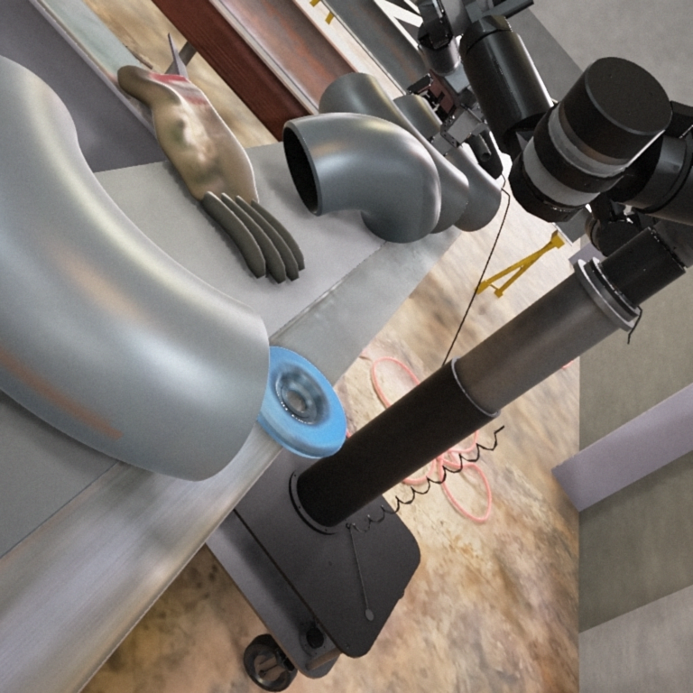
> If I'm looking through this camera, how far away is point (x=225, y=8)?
62.7 in
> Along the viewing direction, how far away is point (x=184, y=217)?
23.4 in
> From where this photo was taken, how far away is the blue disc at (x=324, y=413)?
21.9 in
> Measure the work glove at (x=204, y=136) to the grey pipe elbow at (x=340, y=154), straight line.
5.8 in
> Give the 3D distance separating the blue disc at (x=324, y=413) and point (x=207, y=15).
54.3 in
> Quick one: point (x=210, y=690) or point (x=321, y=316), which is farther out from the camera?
Point (x=210, y=690)
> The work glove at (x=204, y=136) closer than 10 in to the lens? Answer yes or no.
No
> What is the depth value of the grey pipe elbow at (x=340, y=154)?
27.9 in
